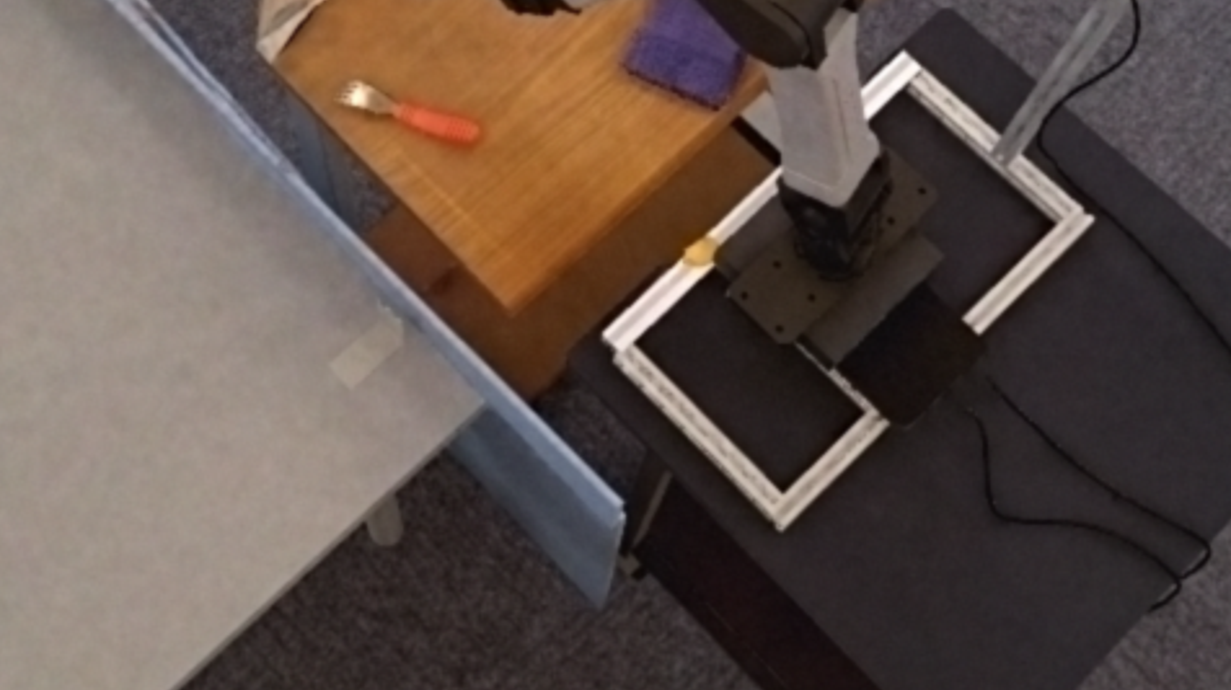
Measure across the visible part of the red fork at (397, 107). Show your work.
Real size ≈ 13.6 cm
Edges: (341, 88), (478, 136)
Size in the image = √((478 − 341)² + (136 − 88)²) = 145 px
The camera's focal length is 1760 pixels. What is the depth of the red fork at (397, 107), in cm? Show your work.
Distance = focal length × real size / size in the image = 1760 × 13.6 / 145 = 165.1 cm
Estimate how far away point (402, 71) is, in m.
1.634
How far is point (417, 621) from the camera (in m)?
2.139
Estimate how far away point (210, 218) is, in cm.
156.3
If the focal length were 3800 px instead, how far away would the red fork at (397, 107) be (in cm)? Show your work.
Distance = focal length × real size / size in the image = 3800 × 13.6 / 145 = 356.4 cm
